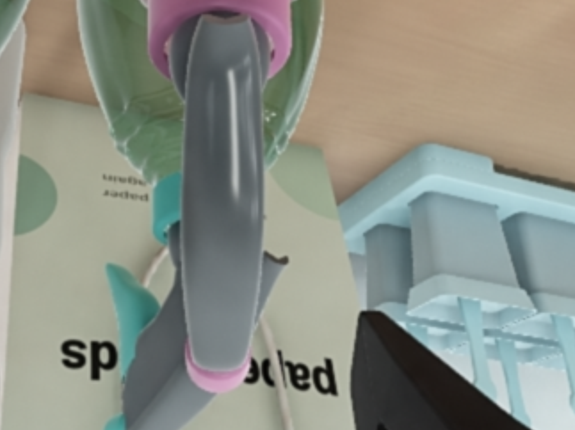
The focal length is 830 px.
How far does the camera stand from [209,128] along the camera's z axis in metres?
0.13

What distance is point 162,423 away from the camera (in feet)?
0.77

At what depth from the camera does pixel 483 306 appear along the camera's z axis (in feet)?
1.59

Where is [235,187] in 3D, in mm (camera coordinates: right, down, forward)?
(-9, -5, 139)

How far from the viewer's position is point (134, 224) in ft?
1.26

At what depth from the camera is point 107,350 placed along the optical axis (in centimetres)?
34.1

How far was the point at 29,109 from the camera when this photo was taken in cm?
40.0

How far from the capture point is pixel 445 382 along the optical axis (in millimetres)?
92

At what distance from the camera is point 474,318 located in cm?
46.7

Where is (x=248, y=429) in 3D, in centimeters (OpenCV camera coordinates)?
(-1.7, 8.7, 34.8)

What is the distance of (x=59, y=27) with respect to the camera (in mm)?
361
